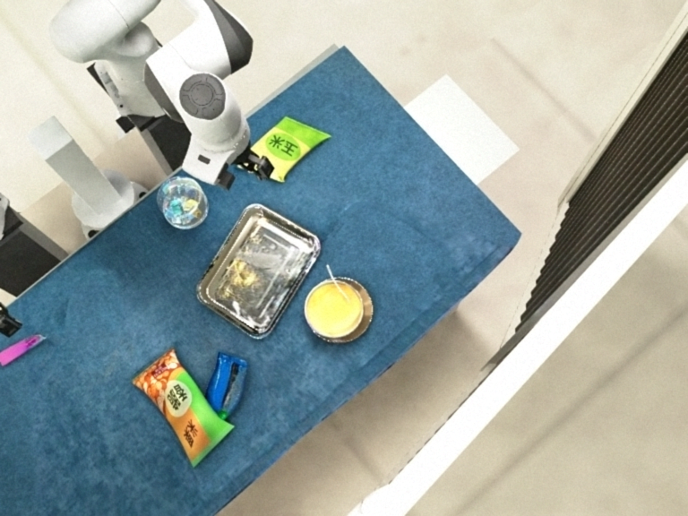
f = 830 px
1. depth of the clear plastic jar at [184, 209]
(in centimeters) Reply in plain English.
Close to 177 cm.
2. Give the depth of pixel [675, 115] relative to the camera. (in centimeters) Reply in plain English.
Somewhere near 132 cm.
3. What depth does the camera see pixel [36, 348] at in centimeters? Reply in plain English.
Looks like 177 cm.
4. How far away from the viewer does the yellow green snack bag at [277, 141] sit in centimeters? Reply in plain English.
185 cm or so.
